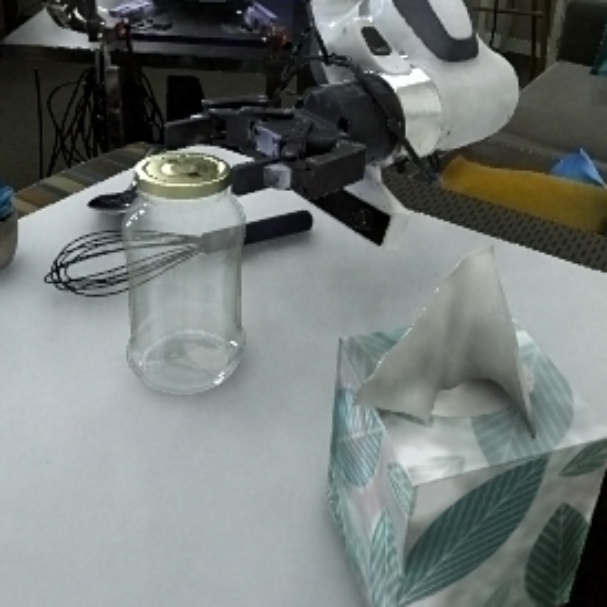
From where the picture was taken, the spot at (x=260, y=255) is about 75.9 centimeters away.
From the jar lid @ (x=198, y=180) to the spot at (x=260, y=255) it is 25.3 centimeters.
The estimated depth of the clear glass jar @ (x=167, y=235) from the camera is 51.5 centimeters.
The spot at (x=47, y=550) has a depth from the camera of 49.2 centimeters.
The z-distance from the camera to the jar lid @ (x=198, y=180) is 50.9 centimeters.
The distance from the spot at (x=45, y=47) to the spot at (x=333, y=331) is 71.1 centimeters.
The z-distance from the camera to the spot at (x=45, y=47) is 108.9 centimeters.
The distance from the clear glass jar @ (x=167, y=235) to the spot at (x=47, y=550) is 19.5 centimeters.
